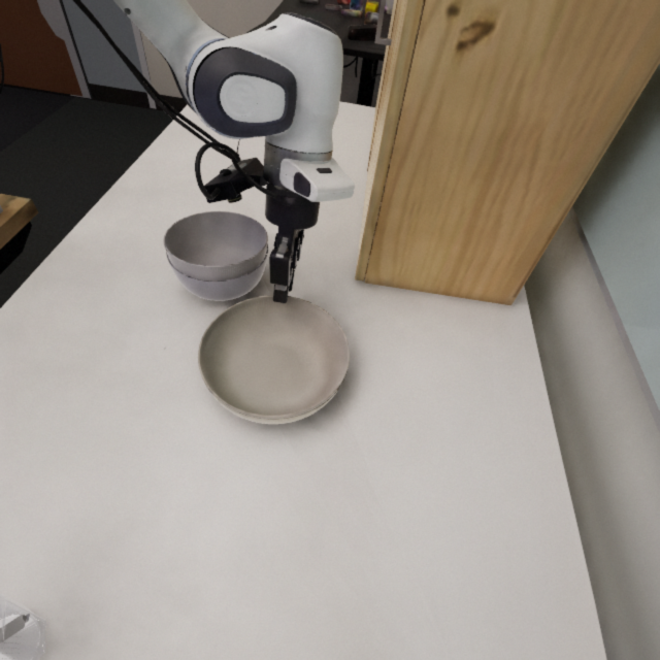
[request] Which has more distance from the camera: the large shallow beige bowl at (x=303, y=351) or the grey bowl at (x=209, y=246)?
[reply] grey bowl
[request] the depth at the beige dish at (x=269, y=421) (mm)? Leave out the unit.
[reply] 557
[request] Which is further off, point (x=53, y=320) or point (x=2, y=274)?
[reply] point (x=2, y=274)
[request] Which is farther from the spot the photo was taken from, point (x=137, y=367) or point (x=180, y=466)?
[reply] point (x=137, y=367)
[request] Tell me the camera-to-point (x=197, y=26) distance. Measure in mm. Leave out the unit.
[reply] 499
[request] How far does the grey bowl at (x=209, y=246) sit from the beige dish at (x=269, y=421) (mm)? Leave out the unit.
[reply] 382
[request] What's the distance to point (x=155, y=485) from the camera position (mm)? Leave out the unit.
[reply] 531
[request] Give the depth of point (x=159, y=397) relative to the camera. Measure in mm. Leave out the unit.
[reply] 610
